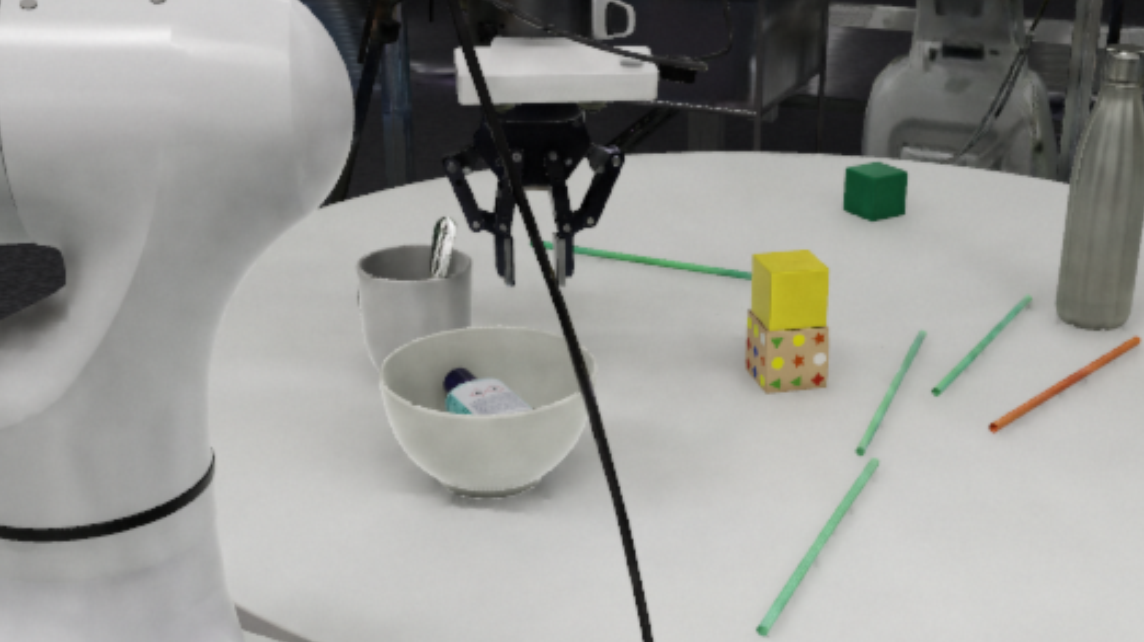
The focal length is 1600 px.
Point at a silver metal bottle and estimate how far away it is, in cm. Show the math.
Pixel: (1096, 222)
Edges: (1091, 330), (1121, 87)
Size in the image = sqrt((1121 - 1091)^2 + (330 - 87)^2) = 245 px
Real size: about 21.7 cm
Distance = focal length * real size / size in the image = 1600 * 21.7 / 245 = 141.7 cm
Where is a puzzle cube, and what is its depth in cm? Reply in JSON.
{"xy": [803, 367], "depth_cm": 130.0}
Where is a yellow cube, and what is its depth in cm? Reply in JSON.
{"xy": [803, 294], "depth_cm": 127.4}
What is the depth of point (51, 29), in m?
0.614
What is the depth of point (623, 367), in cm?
134.2
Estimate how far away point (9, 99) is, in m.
0.607
